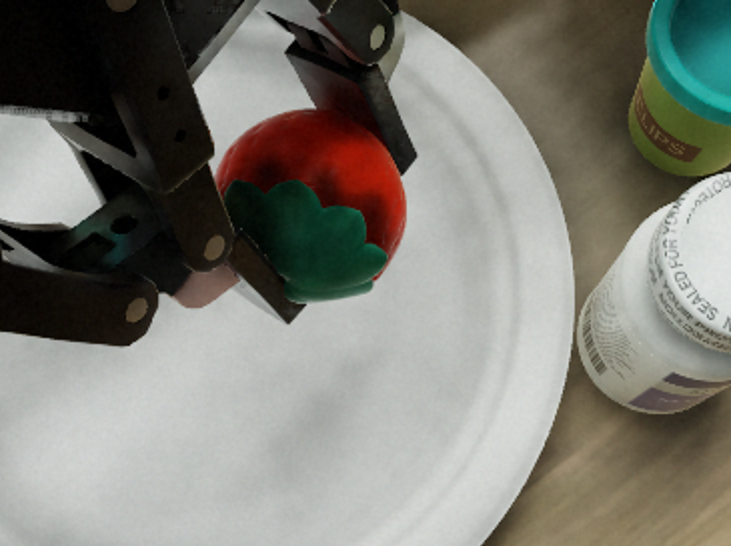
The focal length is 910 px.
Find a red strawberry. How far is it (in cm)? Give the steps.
Location: (337, 203)
Edges: (260, 122), (378, 278)
Size in the image = √((378 - 260)² + (278 - 122)²) = 196 px
Real size ≈ 4.3 cm
Distance = focal length × real size / size in the image = 910 × 4.3 / 196 = 20.0 cm
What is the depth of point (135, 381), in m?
0.277
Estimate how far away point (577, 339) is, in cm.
27.5
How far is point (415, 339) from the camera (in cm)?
27.9
